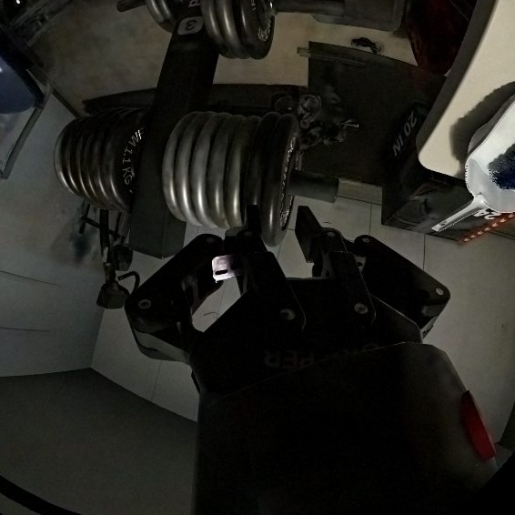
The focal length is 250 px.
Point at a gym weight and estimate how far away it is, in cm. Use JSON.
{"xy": [270, 217], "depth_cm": 19.5}
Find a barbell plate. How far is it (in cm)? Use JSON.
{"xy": [183, 173], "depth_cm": 21.3}
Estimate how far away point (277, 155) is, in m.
0.18
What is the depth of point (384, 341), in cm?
6.5
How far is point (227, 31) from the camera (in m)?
0.23
